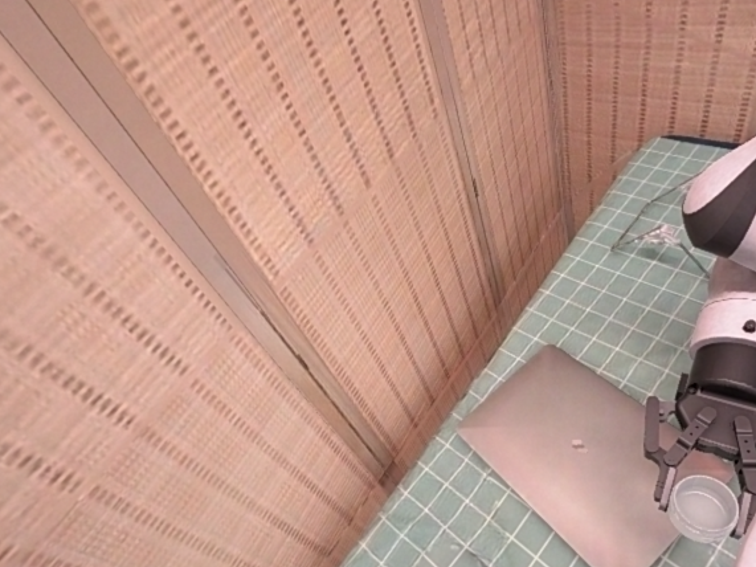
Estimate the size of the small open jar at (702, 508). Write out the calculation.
Physical span ~ 5.5 cm
Edges: (689, 537), (717, 480)
Span in the image = sqrt((717 - 689)**2 + (537 - 480)**2) = 64 px
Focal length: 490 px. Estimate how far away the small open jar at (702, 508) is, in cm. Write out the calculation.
Depth = focal length * physical span / span in the image = 490 * 5.5 / 64 = 42.1 cm
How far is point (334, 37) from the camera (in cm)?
54.4
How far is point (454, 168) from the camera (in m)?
0.822
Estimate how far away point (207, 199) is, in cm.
46.7
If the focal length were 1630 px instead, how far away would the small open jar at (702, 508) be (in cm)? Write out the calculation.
Depth = focal length * physical span / span in the image = 1630 * 5.5 / 64 = 140.1 cm
